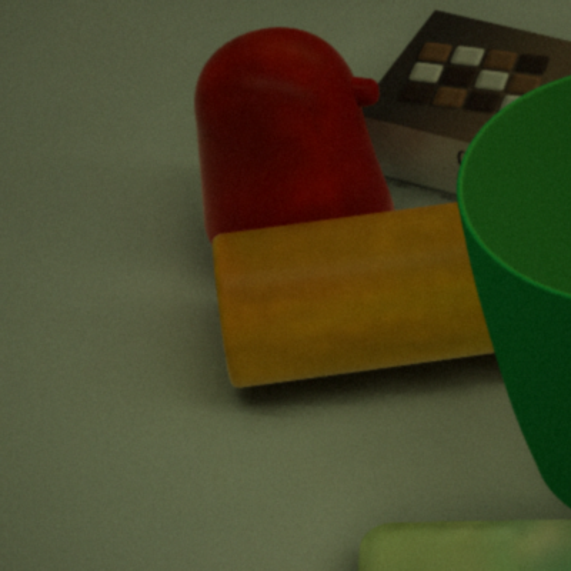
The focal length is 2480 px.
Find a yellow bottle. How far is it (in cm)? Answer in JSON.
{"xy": [331, 281], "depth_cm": 55.7}
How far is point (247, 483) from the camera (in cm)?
55.7
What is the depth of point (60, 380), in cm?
58.5
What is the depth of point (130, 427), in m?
0.572
